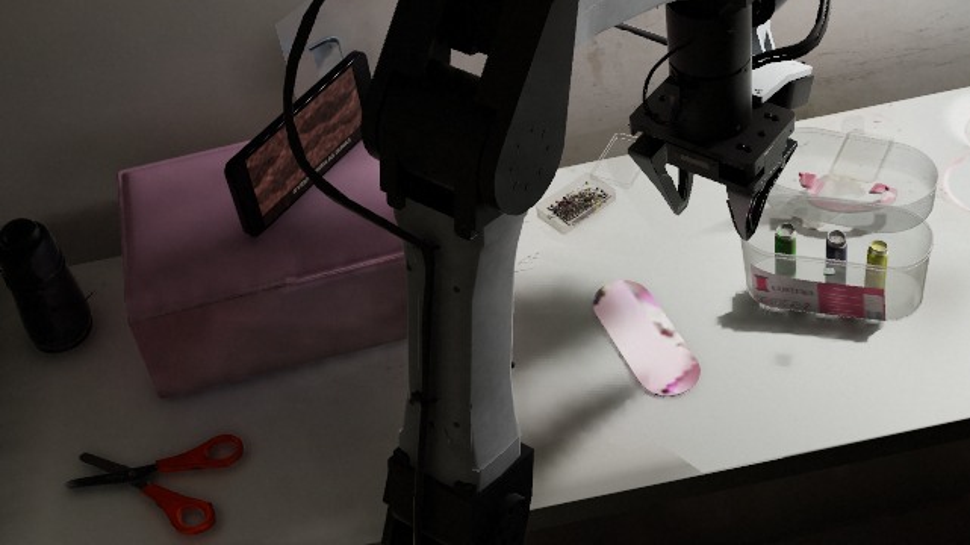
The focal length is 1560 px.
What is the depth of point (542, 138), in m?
0.82
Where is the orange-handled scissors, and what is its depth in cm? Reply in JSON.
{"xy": [177, 507], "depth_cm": 114.7}
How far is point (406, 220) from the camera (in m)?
0.86
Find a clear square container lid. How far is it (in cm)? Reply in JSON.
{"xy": [610, 165], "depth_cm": 137.8}
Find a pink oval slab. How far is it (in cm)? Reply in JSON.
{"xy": [651, 344], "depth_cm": 122.3}
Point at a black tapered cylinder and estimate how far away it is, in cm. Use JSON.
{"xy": [43, 306], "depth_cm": 124.2}
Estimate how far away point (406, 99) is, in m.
0.82
